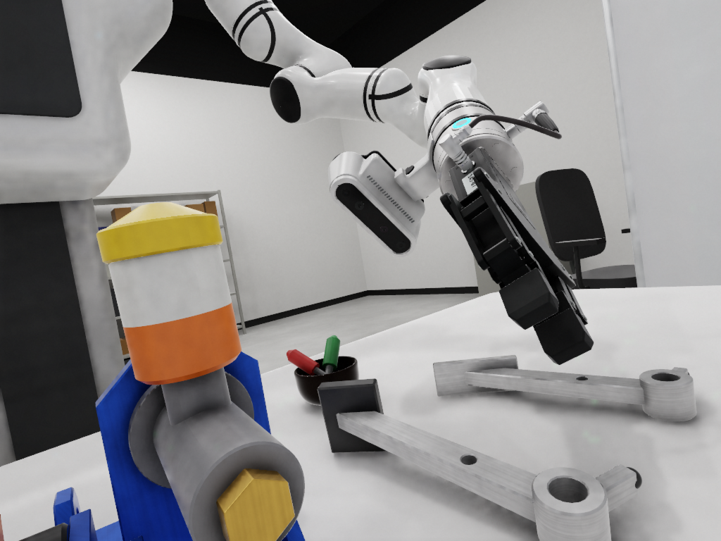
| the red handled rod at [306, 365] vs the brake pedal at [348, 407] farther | the red handled rod |
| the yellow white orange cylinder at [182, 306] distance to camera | 10.2 cm |
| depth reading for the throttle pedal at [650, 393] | 23.0 cm |
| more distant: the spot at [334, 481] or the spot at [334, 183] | the spot at [334, 183] |
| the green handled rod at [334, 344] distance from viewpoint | 35.9 cm |
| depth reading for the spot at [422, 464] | 19.7 cm |
